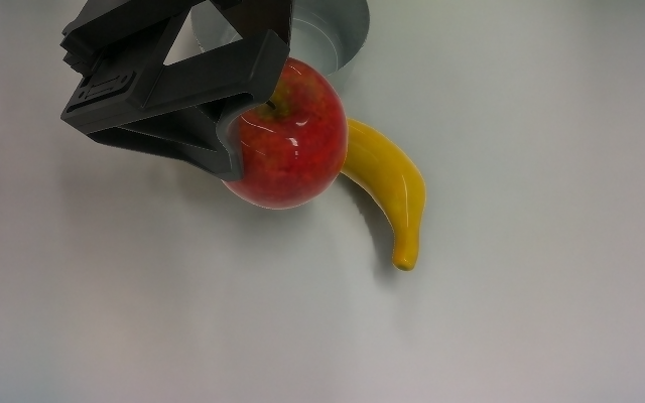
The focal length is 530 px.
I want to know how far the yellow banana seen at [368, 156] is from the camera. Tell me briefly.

About 12.9 in.

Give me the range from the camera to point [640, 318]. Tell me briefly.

Looks like 13.1 in.

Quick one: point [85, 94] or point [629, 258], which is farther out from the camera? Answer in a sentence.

Point [629, 258] is further away.

